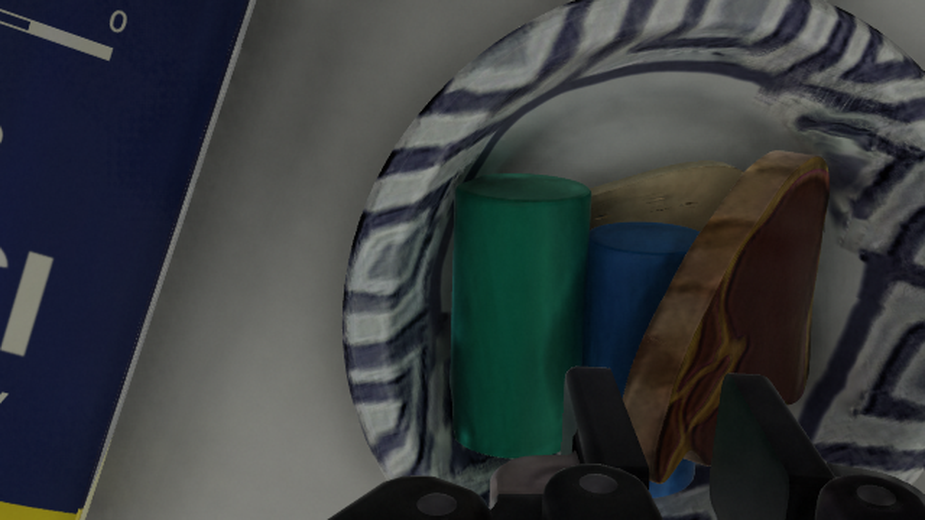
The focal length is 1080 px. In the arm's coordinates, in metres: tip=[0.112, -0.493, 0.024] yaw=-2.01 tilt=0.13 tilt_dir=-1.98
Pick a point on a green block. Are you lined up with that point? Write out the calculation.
Green block: at (516, 395)
Where the gripper would land: (560, 292)
Error right in the image ≈ -0.009 m
Error up in the image ≈ -0.024 m
Image right, in the arm's axes = (cos(yaw), sin(yaw)) = (cos(-2.01), sin(-2.01)) = (-0.425, -0.905)
Image up, in the arm's axes = (-sin(yaw), cos(yaw)) = (0.905, -0.425)
Move = error right * image right + error up * image up = -0.009 * (-0.425, -0.905) + (-0.024) * (0.905, -0.425) = (-0.018, 0.018) m
Goal = tip + move = (0.112, -0.493) + (-0.018, 0.018) = (0.094, -0.475) m
Length of the move = sqrt((-0.018)^2 + 0.018^2) = 0.025 m
Lined up (within 0.02 m)? 0.025 >= 0.02, so no
